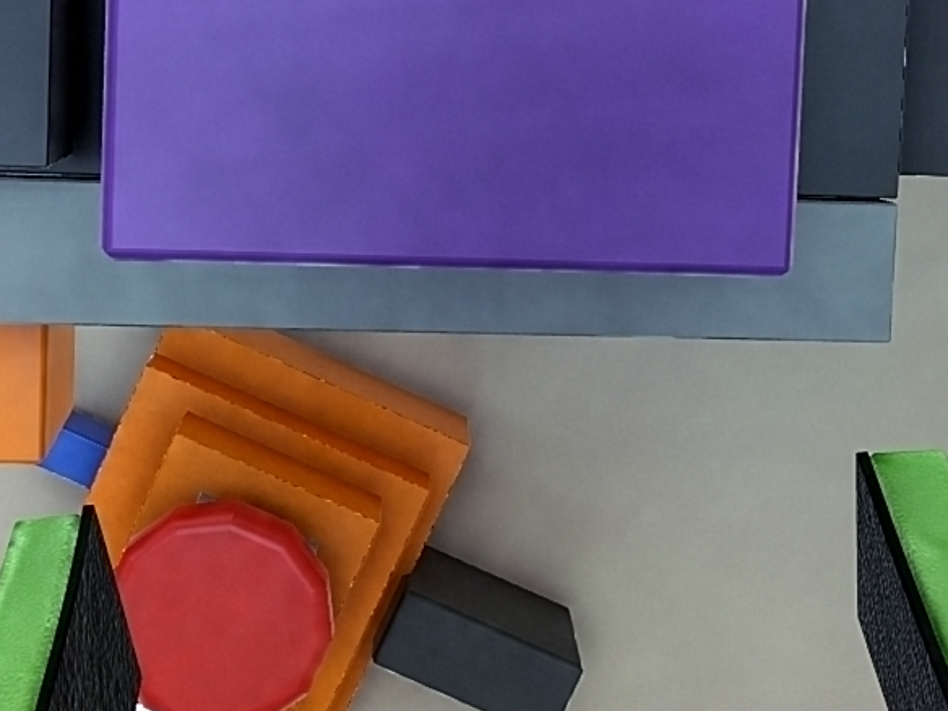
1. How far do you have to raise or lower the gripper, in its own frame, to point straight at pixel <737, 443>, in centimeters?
Move the gripper 17.3 centimeters down.
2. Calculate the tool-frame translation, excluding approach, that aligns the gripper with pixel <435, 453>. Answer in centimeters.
The in-plane displacement from the gripper axis to pixel <435, 453> amounts to 0.4 centimeters to the left and 15.9 centimeters down.
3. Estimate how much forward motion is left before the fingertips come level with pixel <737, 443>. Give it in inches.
Estimated 10.2 inches.
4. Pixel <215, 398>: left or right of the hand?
I'd say left.
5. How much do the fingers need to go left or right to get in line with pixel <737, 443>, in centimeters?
That's 8.5 centimeters to the right.
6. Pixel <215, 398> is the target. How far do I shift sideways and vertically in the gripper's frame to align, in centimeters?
Go 6.4 centimeters to the left and 13.7 centimeters down.
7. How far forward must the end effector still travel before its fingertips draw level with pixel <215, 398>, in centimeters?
Approx. 22.5 centimeters.
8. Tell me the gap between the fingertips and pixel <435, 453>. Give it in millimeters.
Estimated at 283 millimeters.
